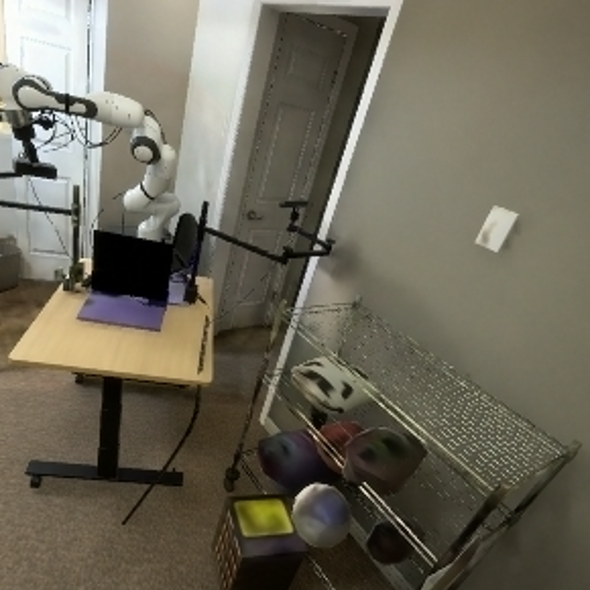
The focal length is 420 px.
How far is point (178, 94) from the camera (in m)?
2.700
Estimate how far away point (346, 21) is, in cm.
239.9
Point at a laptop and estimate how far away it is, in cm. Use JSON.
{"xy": [123, 271], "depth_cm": 180.2}
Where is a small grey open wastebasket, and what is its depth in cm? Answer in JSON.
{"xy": [9, 273], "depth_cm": 301.4}
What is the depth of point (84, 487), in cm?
186.4
